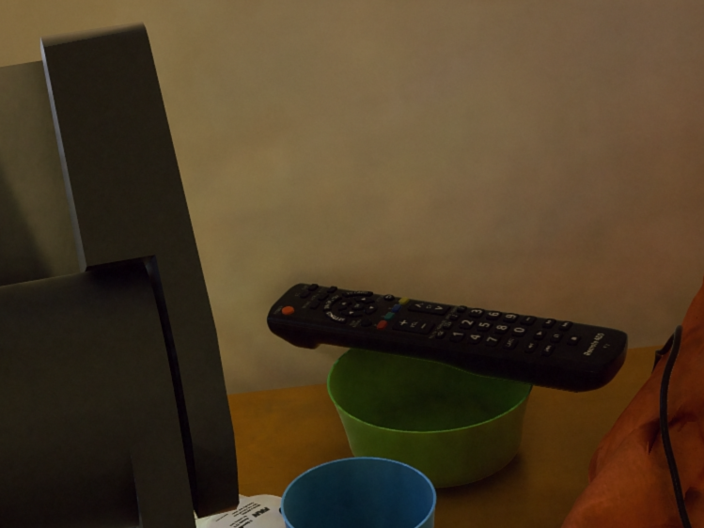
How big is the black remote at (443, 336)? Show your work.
True size ≈ 21.5 cm
Edges: (269, 310), (623, 364)
Apparent size = √((623 − 269)² + (364 − 310)²) = 358 px
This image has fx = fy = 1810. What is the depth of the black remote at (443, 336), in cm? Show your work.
Depth = focal length × true size ÷ apparent size = 1810 × 21.5 ÷ 358 = 108.7 cm
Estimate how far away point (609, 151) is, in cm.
110.9
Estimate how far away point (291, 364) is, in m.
1.17
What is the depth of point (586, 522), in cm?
91.9
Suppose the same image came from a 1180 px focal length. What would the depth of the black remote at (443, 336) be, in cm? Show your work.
Depth = focal length × true size ÷ apparent size = 1180 × 21.5 ÷ 358 = 70.9 cm
